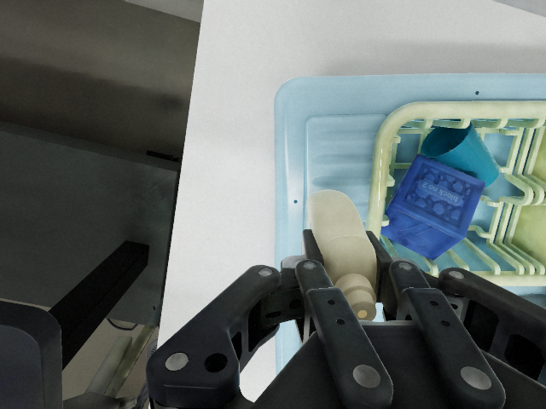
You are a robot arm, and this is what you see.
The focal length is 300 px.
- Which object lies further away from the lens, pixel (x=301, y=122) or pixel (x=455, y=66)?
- pixel (x=455, y=66)
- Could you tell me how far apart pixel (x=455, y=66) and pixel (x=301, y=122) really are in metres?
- approx. 0.184m
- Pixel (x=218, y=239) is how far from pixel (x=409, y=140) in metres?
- approx. 0.225m
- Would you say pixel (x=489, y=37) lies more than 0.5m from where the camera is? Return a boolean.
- false
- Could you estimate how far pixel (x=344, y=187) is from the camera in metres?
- approx. 0.215m
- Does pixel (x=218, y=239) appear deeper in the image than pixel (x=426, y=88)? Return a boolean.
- true
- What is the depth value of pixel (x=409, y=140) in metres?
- approx. 0.261m
